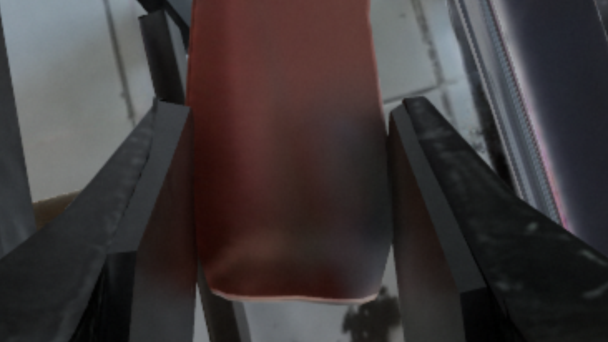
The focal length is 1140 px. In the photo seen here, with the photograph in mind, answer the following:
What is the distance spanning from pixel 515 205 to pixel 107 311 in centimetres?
3.9

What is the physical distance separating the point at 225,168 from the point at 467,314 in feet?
0.208

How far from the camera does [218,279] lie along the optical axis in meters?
0.146

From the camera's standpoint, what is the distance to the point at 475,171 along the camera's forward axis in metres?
0.116

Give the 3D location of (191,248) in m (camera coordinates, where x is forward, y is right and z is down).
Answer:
(0.142, -0.014, 0.010)

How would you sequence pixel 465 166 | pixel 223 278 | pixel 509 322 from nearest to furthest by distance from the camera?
1. pixel 509 322
2. pixel 465 166
3. pixel 223 278

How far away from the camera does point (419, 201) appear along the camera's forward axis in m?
0.114

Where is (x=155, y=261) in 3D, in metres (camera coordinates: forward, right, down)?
(0.108, -0.014, 0.009)

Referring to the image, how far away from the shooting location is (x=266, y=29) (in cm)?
15.3

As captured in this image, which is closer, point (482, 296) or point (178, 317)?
point (482, 296)

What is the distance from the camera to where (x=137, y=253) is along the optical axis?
0.096 metres

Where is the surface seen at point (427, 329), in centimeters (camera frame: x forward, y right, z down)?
(11.8, 1.3, 1.6)

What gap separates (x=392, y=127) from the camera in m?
0.143

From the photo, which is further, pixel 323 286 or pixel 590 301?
pixel 323 286

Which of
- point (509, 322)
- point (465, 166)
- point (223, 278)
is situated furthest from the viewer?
point (223, 278)

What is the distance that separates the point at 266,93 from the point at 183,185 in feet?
0.073

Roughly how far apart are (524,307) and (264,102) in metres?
0.071

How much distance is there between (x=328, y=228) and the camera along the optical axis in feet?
0.482

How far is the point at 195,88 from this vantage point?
151mm

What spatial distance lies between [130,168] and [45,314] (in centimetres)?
3.4

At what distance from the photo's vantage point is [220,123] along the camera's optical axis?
5.90 inches

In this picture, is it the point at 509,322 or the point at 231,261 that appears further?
the point at 231,261
